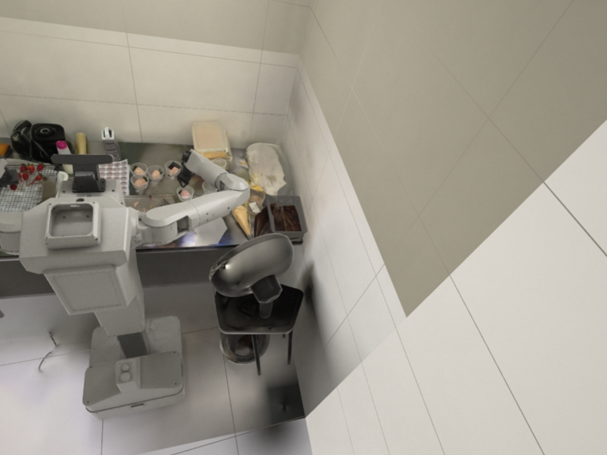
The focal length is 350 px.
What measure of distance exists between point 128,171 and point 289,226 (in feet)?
3.508

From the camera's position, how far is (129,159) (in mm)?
2315

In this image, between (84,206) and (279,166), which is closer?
(84,206)

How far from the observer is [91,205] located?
1053mm

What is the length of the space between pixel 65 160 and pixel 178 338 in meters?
1.429

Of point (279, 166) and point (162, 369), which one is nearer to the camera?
point (162, 369)

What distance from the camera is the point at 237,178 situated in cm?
165.9

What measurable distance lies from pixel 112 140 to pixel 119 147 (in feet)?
0.770

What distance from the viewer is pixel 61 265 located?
1041 mm

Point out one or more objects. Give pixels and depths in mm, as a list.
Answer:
- black stand (250,297): 2160 mm
- black appliance (19,144): 2079 mm
- white cloth (275,169): 2402 mm

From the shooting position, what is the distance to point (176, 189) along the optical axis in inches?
88.31

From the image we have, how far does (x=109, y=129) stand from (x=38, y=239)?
1.376 m

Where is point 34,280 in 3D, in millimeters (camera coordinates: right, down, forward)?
(-1726, 337, 2289)

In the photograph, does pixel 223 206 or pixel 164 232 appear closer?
pixel 164 232

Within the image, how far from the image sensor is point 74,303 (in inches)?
47.11

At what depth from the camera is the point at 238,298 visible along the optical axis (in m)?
2.134

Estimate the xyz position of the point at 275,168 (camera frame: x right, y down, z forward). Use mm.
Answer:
(-199, -406, 2414)

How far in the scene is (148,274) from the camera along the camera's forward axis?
2.487 meters
